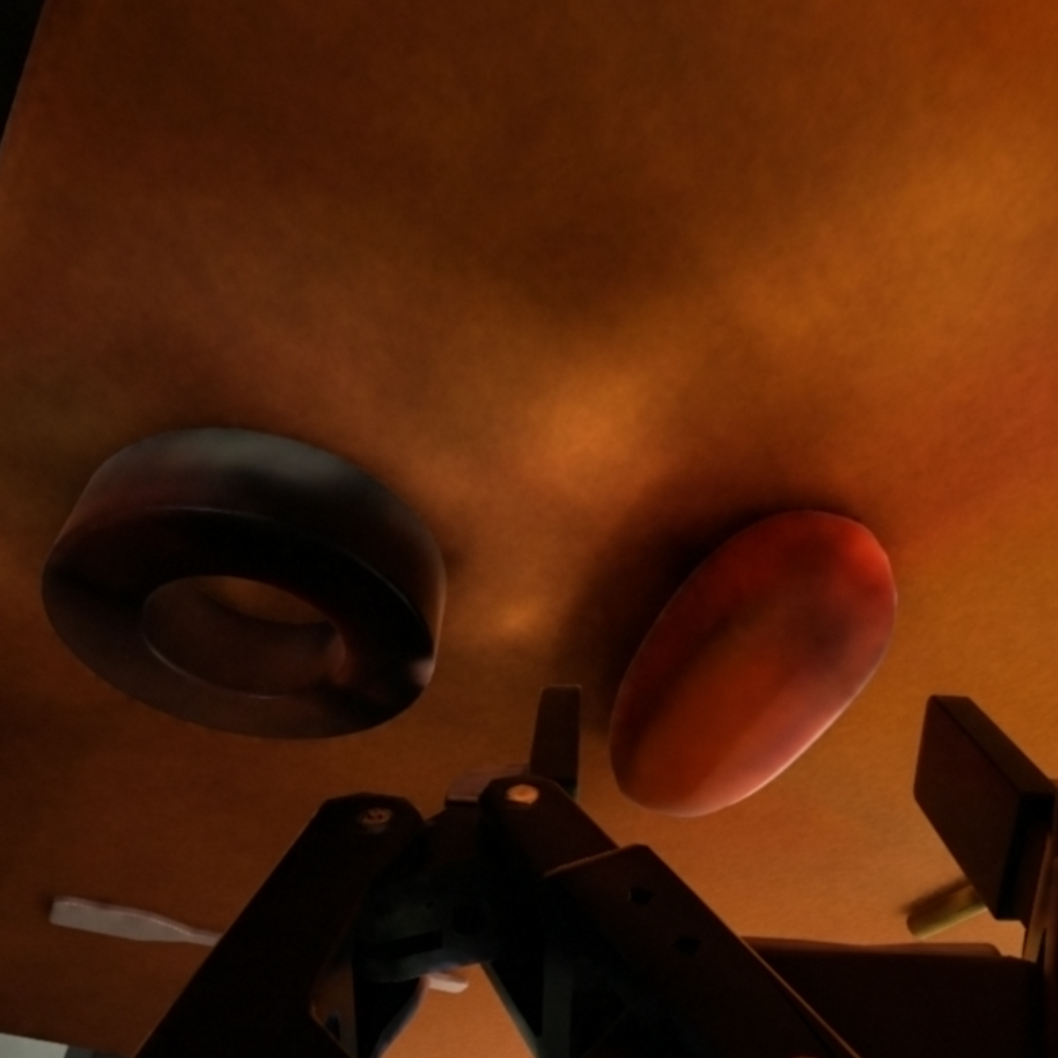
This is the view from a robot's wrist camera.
To grasp the reddish-orange oval capsule, the gripper must open about 4.0 centimetres.
Of the two, the reddish-orange oval capsule and the thin cylindrical stick, the one nearest the camera is the reddish-orange oval capsule.
Measured from the camera, the white plastic utensil at pixel (98, 911) is 29.9 centimetres away.
